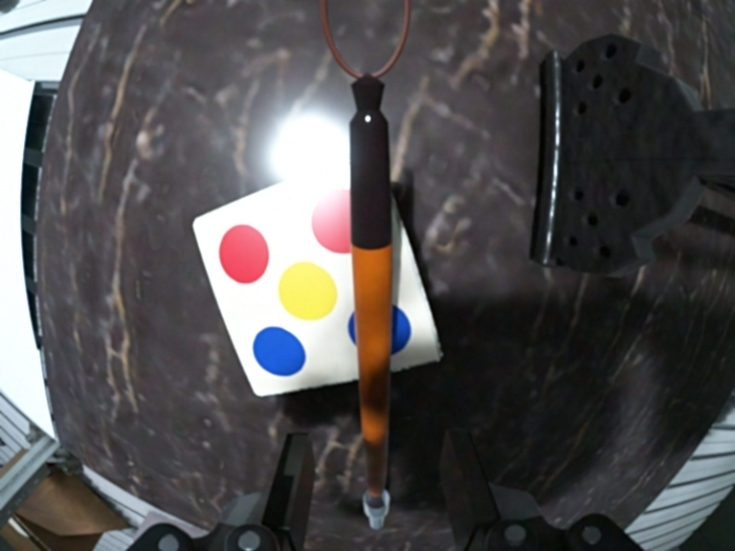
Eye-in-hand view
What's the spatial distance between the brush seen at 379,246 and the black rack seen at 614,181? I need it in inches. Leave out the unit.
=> 3.1
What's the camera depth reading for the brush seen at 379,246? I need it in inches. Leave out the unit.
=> 2.2
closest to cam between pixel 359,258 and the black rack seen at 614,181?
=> pixel 359,258
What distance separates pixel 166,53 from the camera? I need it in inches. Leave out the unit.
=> 4.4
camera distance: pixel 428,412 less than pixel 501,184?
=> No
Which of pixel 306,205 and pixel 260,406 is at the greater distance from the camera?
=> pixel 260,406
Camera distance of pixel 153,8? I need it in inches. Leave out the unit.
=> 4.0
